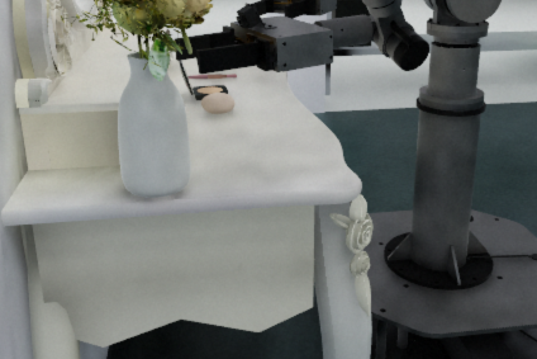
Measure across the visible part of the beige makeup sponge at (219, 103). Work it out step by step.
Actual size ≈ 6.1 cm
Edge pixels: (201, 103), (235, 103)
Size in the image = 235 − 201 = 34 px
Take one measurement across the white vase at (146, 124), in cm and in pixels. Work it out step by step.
Actual size ≈ 8.4 cm
Edge pixels: (118, 126), (187, 122)
Size in the image = √((187 − 118)² + (126 − 122)²) = 69 px
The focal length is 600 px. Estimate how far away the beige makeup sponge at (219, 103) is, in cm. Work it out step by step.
Distance from the camera = focal length × actual size / size in the image = 600 × 6.1 / 34 = 107.6 cm
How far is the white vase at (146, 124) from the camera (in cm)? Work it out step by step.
Distance from the camera = focal length × actual size / size in the image = 600 × 8.4 / 69 = 73.0 cm
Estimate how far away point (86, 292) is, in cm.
81.8
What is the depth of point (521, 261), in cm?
141.8
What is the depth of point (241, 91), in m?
1.244
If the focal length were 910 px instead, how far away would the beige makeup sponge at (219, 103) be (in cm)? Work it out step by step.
Distance from the camera = focal length × actual size / size in the image = 910 × 6.1 / 34 = 163.3 cm
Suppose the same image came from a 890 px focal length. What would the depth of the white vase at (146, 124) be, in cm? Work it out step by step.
Distance from the camera = focal length × actual size / size in the image = 890 × 8.4 / 69 = 108.3 cm
